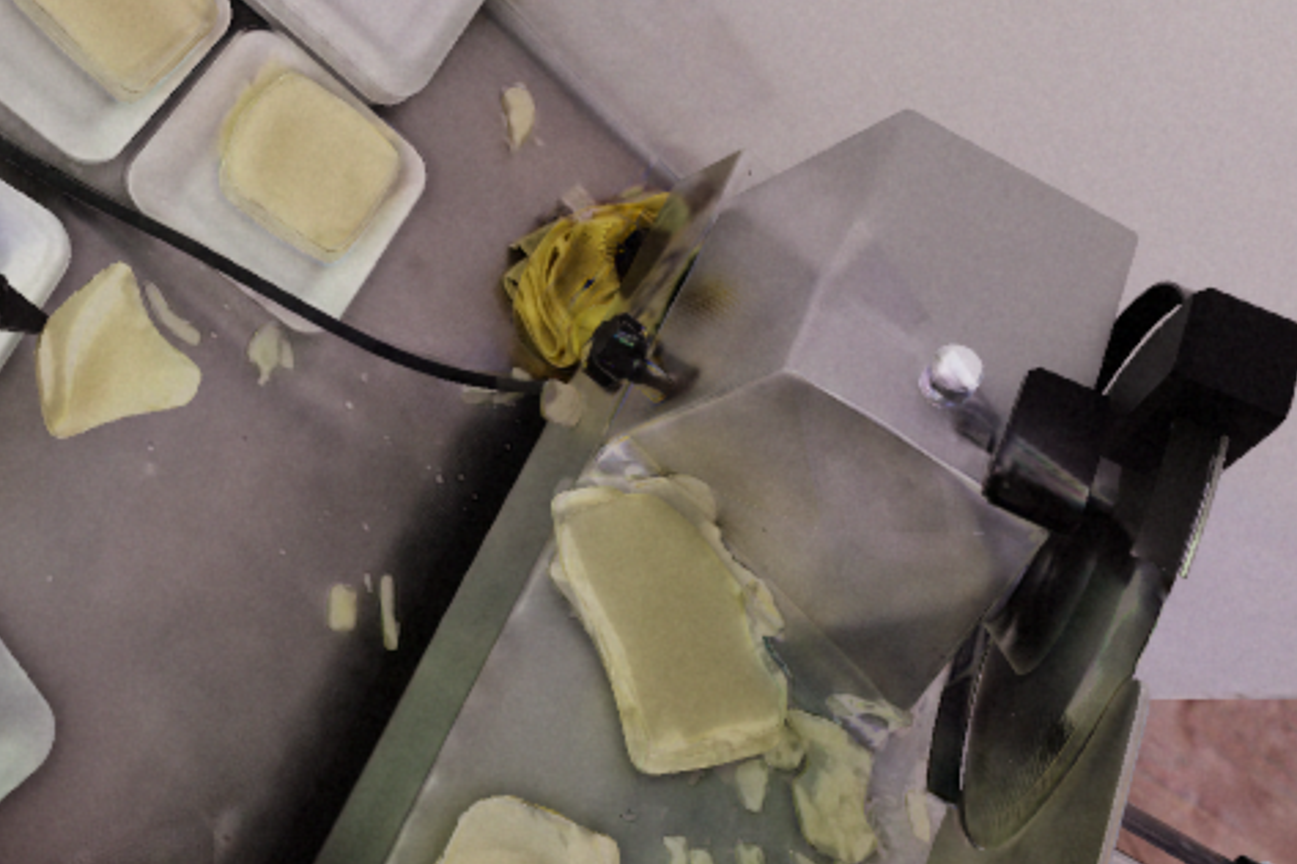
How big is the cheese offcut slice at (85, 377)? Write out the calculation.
True size ≈ 6.6 cm
Edges: (41, 408), (156, 328)
Size in pixels = √((156 - 41)² + (408 - 328)²) = 140 px
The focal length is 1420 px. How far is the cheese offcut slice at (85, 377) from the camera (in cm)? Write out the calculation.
Depth = focal length × true size / size in pixels = 1420 × 6.6 / 140 = 66.9 cm
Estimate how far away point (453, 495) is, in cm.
85.5
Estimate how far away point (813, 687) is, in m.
0.789
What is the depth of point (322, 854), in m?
0.694
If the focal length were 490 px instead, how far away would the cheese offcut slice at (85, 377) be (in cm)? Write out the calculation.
Depth = focal length × true size / size in pixels = 490 × 6.6 / 140 = 23.1 cm
